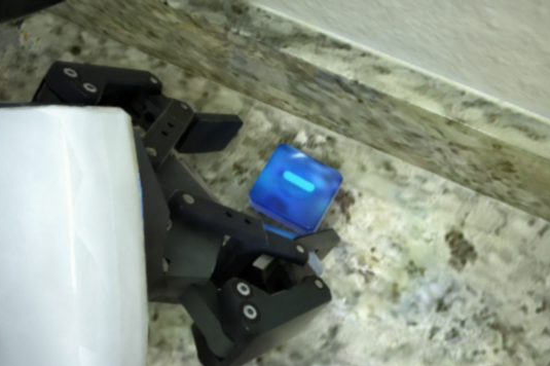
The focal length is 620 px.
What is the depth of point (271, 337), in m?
0.23
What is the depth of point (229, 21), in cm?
30.2
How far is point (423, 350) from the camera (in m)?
0.34
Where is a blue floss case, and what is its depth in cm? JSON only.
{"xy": [308, 193], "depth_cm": 33.9}
